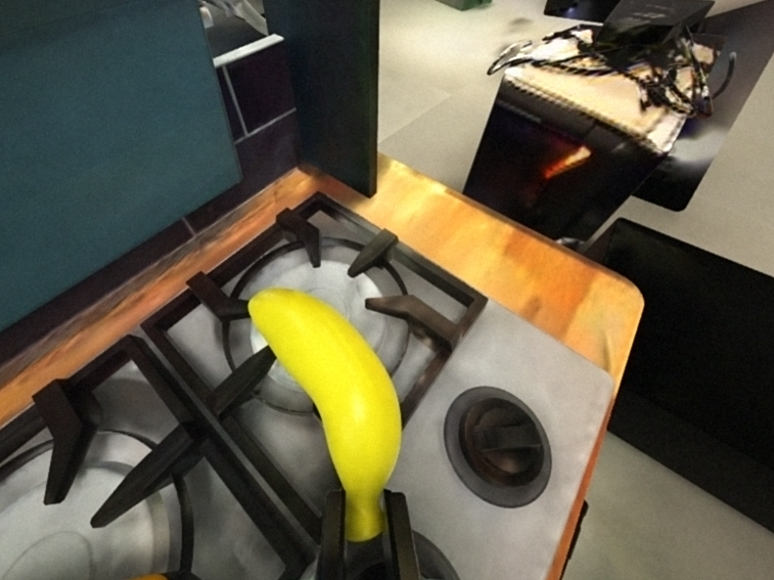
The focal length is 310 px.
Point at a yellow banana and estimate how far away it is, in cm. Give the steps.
Position in the image: (364, 465)
Opposite edges: (296, 290), (381, 490)
Size in the image = √((381 - 296)² + (490 - 290)²) = 217 px
Real size ≈ 7.6 cm
Distance from the camera = focal length · real size / size in the image = 310 · 7.6 / 217 = 10.9 cm
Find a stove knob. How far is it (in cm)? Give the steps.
Position in the image: (493, 436)
Opposite edges: (466, 460), (536, 425)
Size in the image = √((536 - 466)² + (460 - 425)²) = 78 px
Real size ≈ 3.4 cm
Distance from the camera = focal length · real size / size in the image = 310 · 3.4 / 78 = 13.5 cm
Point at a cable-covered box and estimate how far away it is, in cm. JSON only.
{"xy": [562, 87], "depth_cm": 52.8}
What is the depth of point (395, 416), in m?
0.108
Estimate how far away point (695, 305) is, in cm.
61.5
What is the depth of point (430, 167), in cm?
115.3
